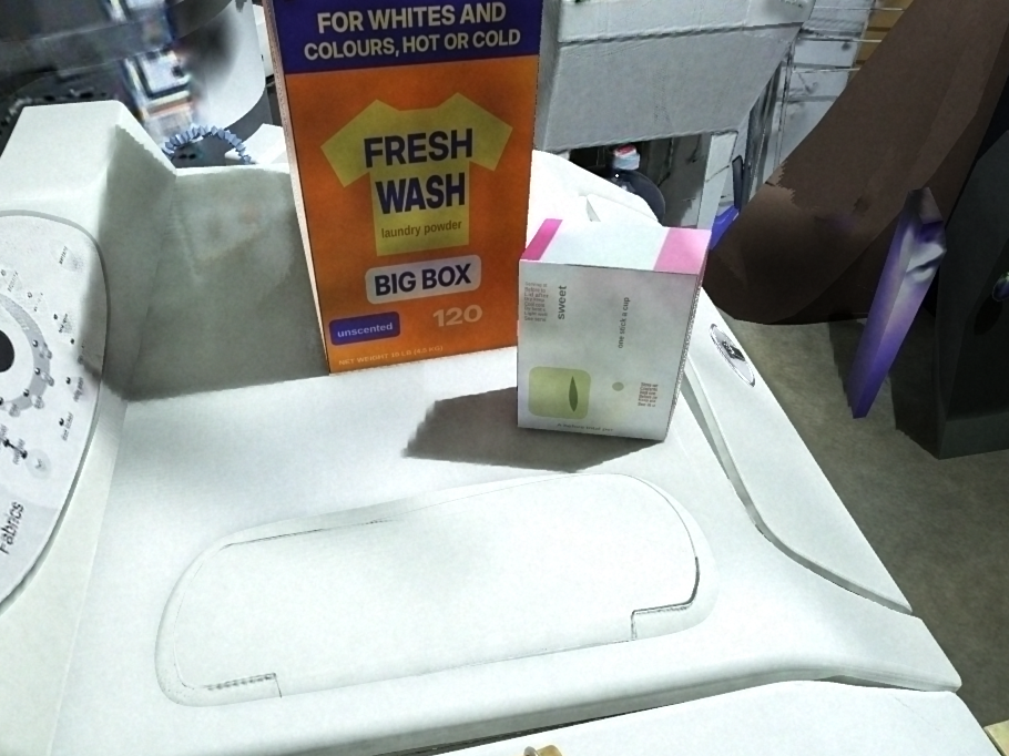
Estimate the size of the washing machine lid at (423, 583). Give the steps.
Real size ~ 33.2 cm
Edges: (158, 628), (705, 537)
Size in pixels = sqrt((705 - 158)**2 + (628 - 537)**2) = 555 px
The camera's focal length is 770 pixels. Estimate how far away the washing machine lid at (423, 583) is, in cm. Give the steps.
Depth = focal length * real size / size in pixels = 770 * 33.2 / 555 = 46.1 cm
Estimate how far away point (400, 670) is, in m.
0.423
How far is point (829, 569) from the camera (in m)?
0.526
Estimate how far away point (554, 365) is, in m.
0.520
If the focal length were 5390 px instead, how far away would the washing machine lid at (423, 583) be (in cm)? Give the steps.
Depth = focal length * real size / size in pixels = 5390 * 33.2 / 555 = 322.4 cm
